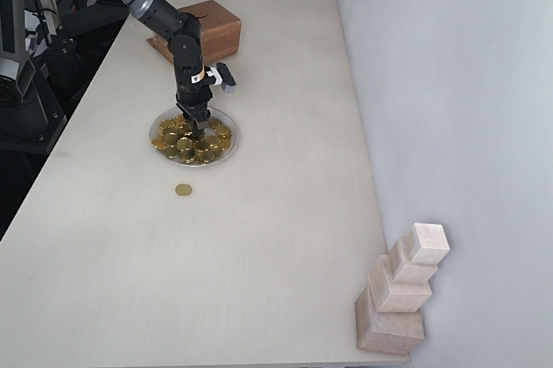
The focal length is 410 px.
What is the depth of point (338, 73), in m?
1.209
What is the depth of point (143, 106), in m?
1.000
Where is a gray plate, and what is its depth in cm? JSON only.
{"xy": [235, 133], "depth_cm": 96.1}
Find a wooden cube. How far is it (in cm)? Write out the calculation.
Pixel: (377, 327)
Endpoints: (355, 314), (422, 324)
Size in pixels = √((422 - 355)² + (324 - 314)²) = 68 px
Real size ≈ 11.2 cm
Depth = focal length × real size / size in pixels = 410 × 11.2 / 68 = 67.5 cm
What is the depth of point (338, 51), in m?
1.292
